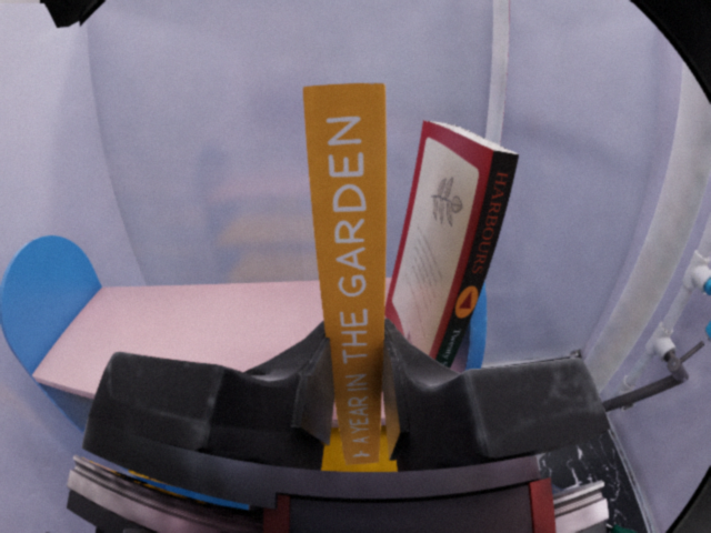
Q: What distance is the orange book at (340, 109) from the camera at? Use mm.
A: 74
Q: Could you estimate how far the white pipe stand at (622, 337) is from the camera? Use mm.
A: 136
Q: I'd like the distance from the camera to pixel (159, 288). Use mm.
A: 387
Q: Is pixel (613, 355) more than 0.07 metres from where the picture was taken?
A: Yes
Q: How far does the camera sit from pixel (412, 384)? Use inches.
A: 2.8
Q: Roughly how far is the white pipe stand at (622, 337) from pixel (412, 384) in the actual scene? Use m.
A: 0.162
